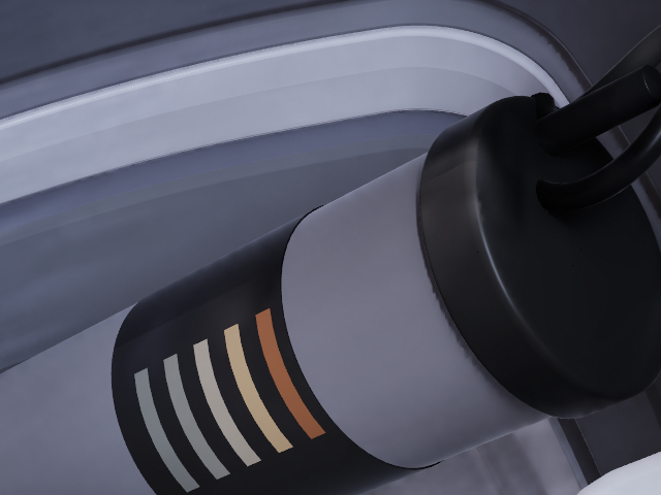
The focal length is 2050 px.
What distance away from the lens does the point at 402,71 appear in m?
0.476

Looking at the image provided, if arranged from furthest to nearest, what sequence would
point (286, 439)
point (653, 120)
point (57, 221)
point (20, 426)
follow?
point (57, 221), point (20, 426), point (286, 439), point (653, 120)

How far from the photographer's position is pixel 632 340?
1.294ft

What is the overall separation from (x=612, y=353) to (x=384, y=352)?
0.043 metres

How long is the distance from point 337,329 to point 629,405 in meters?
0.085

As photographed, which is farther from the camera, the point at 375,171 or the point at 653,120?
the point at 375,171

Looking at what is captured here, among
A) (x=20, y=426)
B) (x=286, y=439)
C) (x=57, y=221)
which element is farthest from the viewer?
(x=57, y=221)

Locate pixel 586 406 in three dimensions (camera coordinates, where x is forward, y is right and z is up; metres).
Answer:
(0.386, 0.048, -0.030)

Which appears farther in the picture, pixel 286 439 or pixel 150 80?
pixel 150 80

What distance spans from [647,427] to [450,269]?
3.42 inches

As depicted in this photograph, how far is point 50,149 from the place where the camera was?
468mm

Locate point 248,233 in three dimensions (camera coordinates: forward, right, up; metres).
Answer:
(0.500, -0.020, 0.003)

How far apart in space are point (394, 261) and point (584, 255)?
0.120 ft

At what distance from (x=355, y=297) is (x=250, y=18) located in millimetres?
98

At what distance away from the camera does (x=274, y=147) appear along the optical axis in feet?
1.601

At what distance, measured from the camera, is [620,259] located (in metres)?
0.401

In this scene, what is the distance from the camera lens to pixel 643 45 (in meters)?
0.387

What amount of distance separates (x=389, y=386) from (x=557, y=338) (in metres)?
0.036

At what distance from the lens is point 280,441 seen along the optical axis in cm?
41.0

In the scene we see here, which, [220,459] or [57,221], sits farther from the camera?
[57,221]

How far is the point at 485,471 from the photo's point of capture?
20.16 inches

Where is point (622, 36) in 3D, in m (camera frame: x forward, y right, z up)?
(0.424, 0.060, 0.044)

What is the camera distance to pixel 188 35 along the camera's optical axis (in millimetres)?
464
